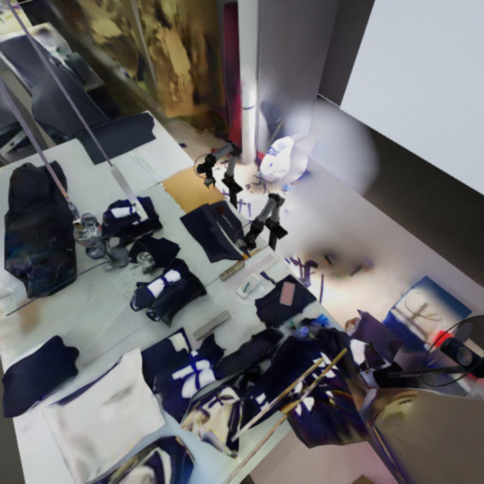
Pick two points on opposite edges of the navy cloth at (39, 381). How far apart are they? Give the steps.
Real size ≈ 29.9 cm
Edges: (23, 358), (50, 396)
Size in the image = sqrt((50 - 23)^2 + (396 - 358)^2) = 47 px
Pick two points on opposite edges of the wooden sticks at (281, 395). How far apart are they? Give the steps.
Real size ≈ 62.3 cm
Edges: (231, 440), (323, 358)
Size in the image = sqrt((323 - 231)^2 + (440 - 358)^2) = 123 px
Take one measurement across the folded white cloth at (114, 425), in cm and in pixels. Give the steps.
Real size ≈ 47.5 cm
Edges: (87, 384), (130, 449)
Size in the image = sqrt((130 - 87)^2 + (449 - 384)^2) = 78 px
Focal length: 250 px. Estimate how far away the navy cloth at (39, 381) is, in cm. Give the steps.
Depth = focal length * real size / size in the image = 250 * 29.9 / 47 = 159.0 cm
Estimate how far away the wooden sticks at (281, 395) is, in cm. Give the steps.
Depth = focal length * real size / size in the image = 250 * 62.3 / 123 = 126.6 cm
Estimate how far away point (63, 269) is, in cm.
192.2
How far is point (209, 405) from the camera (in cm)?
137.3
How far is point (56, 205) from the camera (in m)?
2.19
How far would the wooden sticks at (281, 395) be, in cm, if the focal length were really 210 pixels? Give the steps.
Depth = focal length * real size / size in the image = 210 * 62.3 / 123 = 106.4 cm
